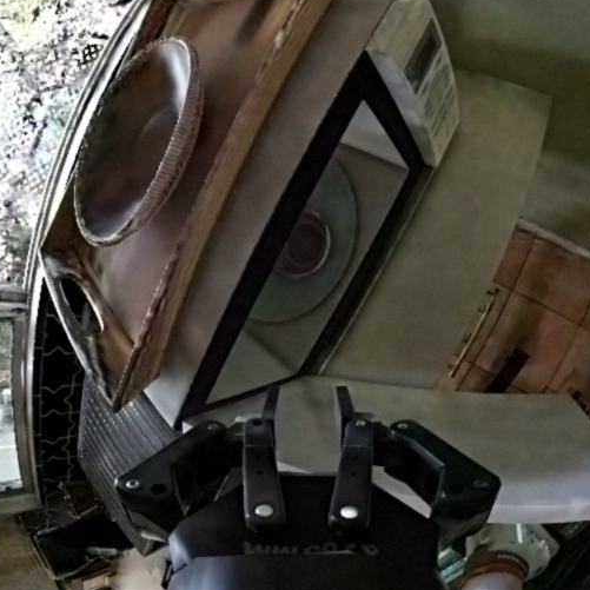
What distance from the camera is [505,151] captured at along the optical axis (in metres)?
0.402

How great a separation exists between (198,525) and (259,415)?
0.076m

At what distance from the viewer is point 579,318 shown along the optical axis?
984 mm

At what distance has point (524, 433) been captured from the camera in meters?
0.262

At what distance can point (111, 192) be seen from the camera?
1.165 feet

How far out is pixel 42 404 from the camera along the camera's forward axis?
641 millimetres

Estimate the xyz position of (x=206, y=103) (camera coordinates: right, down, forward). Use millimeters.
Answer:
(-100, -205, 303)

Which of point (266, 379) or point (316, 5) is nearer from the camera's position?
point (316, 5)

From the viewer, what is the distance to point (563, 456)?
198 mm

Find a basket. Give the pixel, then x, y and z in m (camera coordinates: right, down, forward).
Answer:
(158, 90), at (-0.174, -0.245, 0.321)

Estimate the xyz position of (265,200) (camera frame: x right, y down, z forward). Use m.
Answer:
(-0.025, -0.078, 0.264)

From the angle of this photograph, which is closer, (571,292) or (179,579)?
(179,579)

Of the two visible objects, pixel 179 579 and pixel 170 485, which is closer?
pixel 179 579

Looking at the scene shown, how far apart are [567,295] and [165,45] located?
1.497 m

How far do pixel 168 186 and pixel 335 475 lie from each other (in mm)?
253

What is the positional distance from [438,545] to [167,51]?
17.48 inches

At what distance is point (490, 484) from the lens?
87 mm

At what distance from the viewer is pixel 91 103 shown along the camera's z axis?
462 mm
